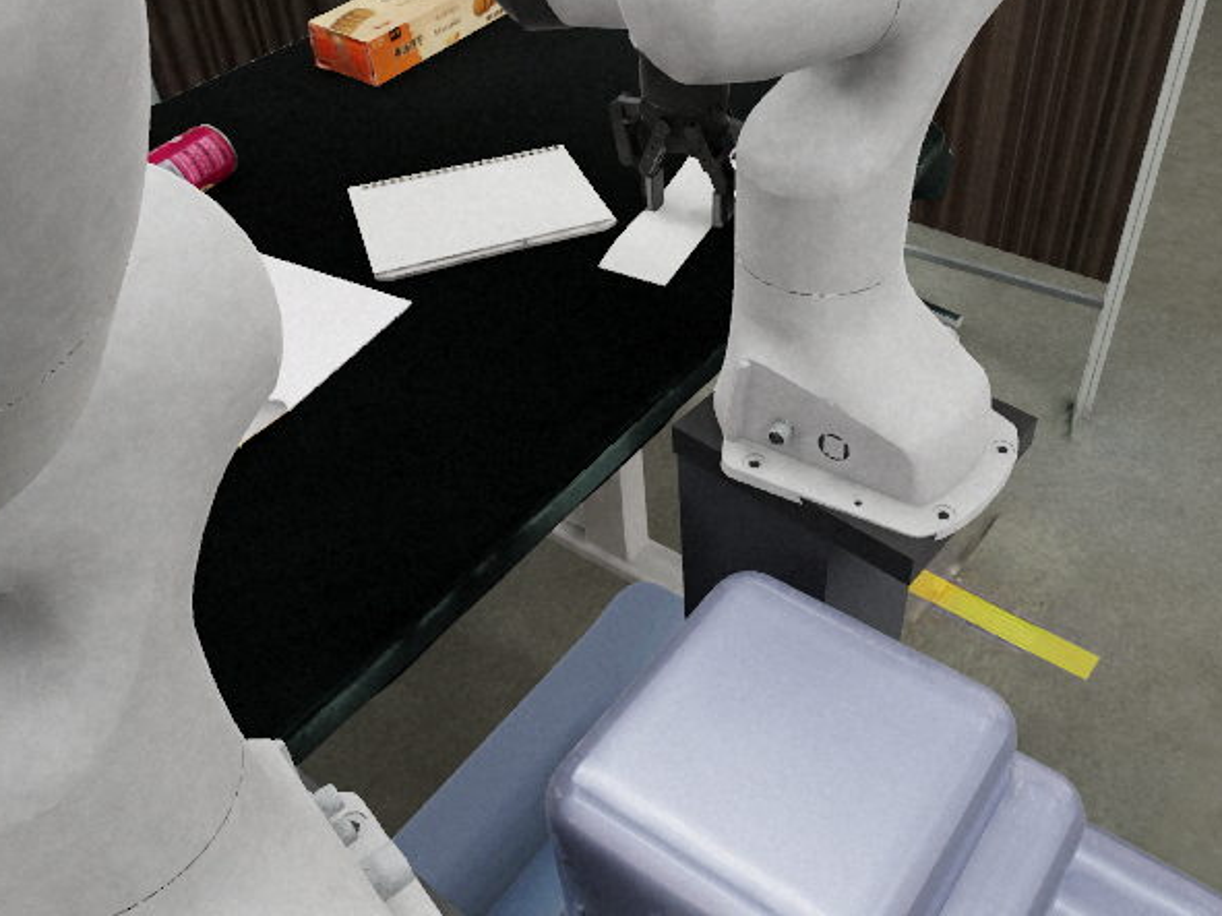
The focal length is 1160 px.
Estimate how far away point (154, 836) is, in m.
0.423
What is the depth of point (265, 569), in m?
0.756
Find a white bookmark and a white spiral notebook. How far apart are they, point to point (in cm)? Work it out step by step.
White bookmark: pixel (679, 224), depth ≈ 105.8 cm
White spiral notebook: pixel (449, 224), depth ≈ 103.8 cm
Gap across the image ≈ 20.3 cm
Depth gap = 105.8 - 103.8 = 2.0 cm
Straight-line distance = √(gap across the image² + depth gap²) = √(20.3² + 2.0²) = 20.4 cm
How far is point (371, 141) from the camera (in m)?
1.160
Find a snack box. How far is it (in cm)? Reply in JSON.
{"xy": [416, 32], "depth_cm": 126.4}
